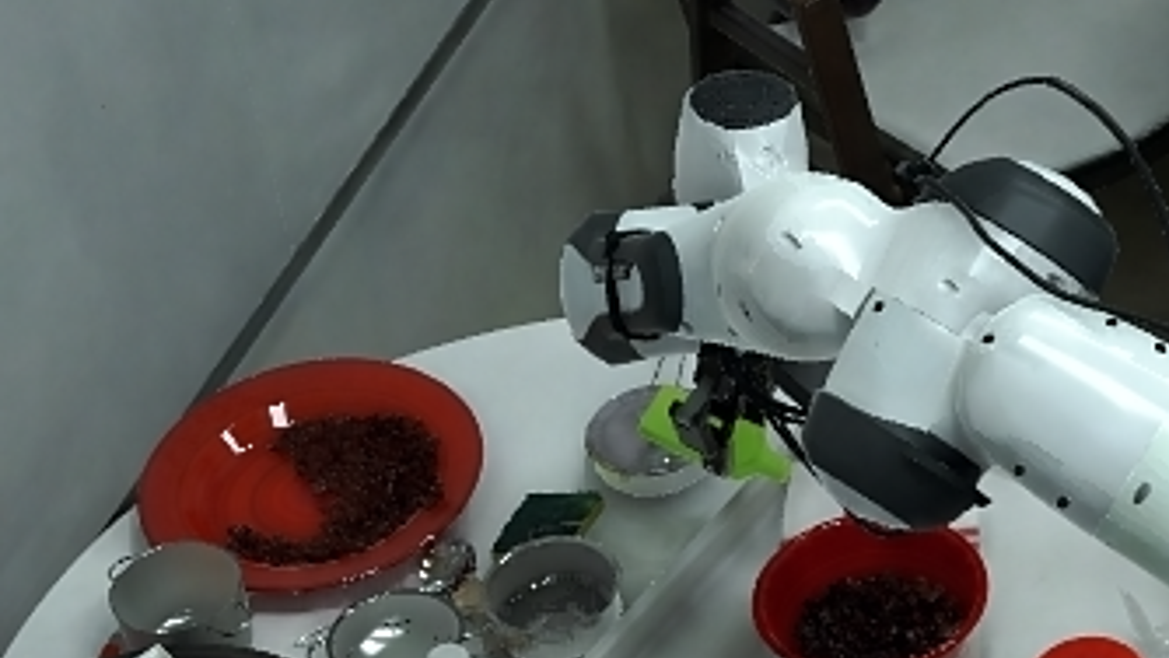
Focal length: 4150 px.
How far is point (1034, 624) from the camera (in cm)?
288.6
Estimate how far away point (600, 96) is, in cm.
415.4
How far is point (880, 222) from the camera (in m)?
2.333
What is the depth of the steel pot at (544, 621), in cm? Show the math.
Physical size ~ 10.3 cm
Edges: (501, 646), (601, 546)
Size in the image = sqrt((601 - 501)**2 + (646 - 546)**2) = 141 px
Distance from the camera = focal length * physical size / size in the image = 4150 * 10.3 / 141 = 303.2 cm
